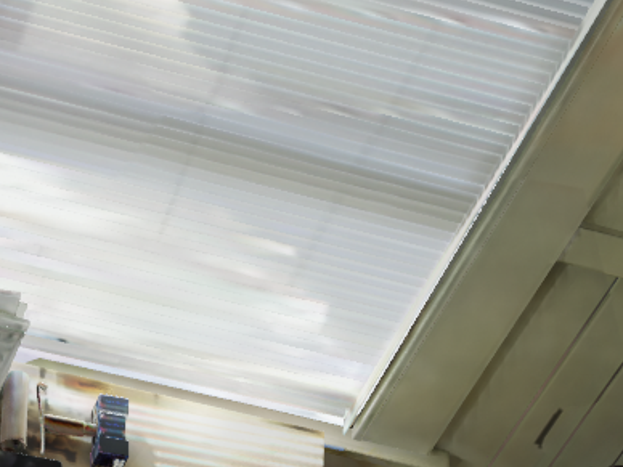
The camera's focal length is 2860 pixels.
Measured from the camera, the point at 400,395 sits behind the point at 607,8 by 0.58 meters.
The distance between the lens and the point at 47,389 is 4.06 meters.
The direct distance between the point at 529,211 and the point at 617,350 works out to 0.35 meters.
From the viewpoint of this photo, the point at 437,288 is 3.99 meters away.
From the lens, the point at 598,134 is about 3.71 meters away.
